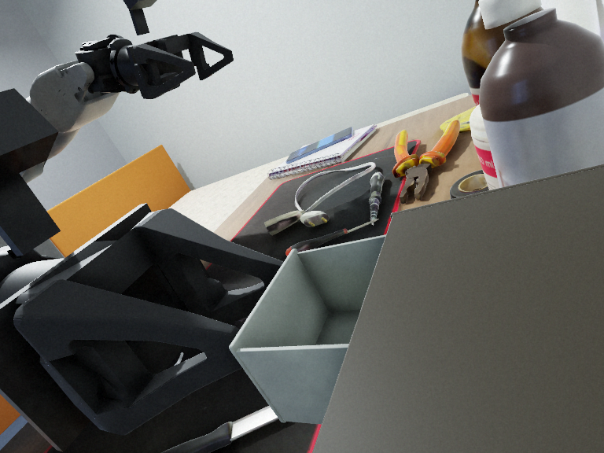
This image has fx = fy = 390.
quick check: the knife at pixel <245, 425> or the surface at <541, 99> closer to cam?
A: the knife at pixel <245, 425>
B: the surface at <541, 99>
B: the surface at <541, 99>
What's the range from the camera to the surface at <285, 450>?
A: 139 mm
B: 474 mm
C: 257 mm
C: 257 mm
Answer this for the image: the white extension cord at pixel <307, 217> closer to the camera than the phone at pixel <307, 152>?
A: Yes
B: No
A: Yes
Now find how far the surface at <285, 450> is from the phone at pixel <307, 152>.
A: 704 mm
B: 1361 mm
A: 704 mm
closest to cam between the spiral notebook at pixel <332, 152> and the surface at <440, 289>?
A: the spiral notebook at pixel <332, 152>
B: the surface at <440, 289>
B: the surface at <440, 289>
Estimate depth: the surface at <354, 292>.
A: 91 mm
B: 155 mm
B: 155 mm
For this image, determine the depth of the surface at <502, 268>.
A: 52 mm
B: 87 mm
B: 87 mm
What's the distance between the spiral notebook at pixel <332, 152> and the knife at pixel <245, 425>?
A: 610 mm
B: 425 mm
A: 610 mm
